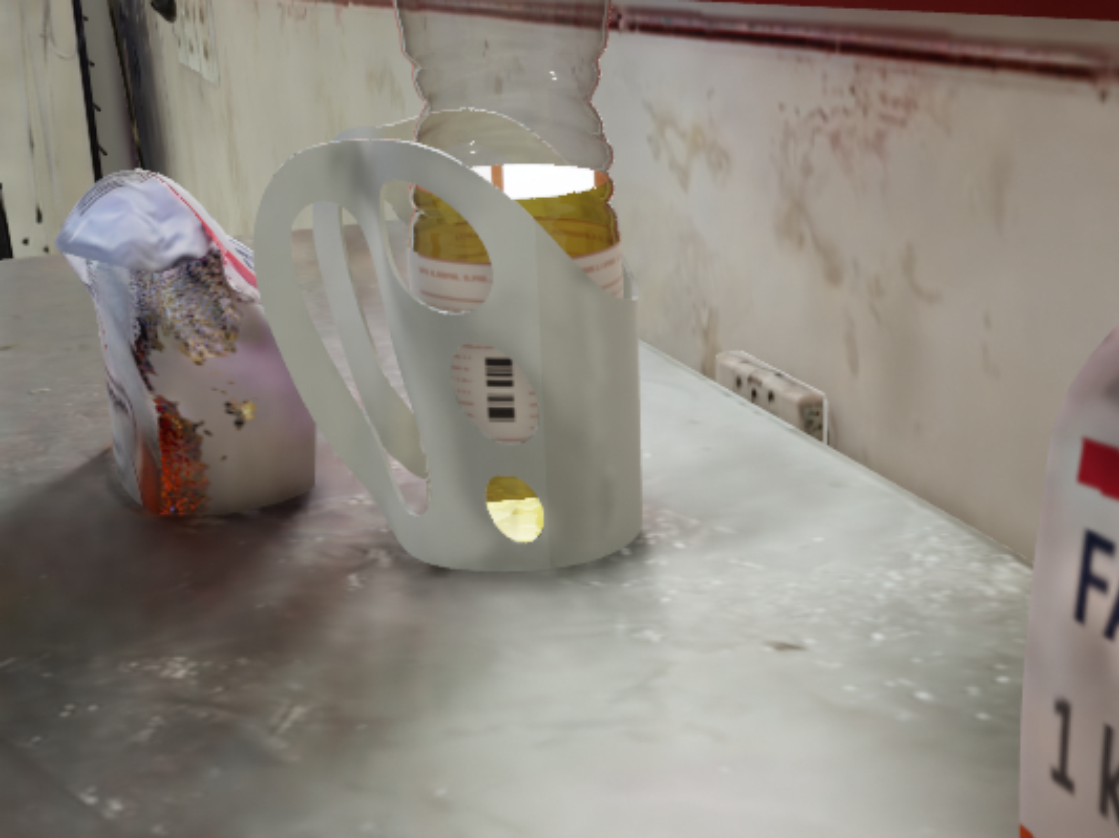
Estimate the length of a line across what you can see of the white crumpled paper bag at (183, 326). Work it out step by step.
True size ~ 13.3 cm
Edge pixels: (141, 170), (233, 512)
Apparent size = sqrt((233 - 141)**2 + (512 - 170)**2) = 354 px
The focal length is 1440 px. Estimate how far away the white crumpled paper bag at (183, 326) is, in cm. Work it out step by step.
Depth = focal length * true size / apparent size = 1440 * 13.3 / 354 = 54.1 cm
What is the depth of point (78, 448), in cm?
62.1
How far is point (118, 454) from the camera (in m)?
0.573
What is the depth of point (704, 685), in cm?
42.4
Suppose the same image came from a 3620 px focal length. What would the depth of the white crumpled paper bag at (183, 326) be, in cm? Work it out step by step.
Depth = focal length * true size / apparent size = 3620 * 13.3 / 354 = 136.0 cm
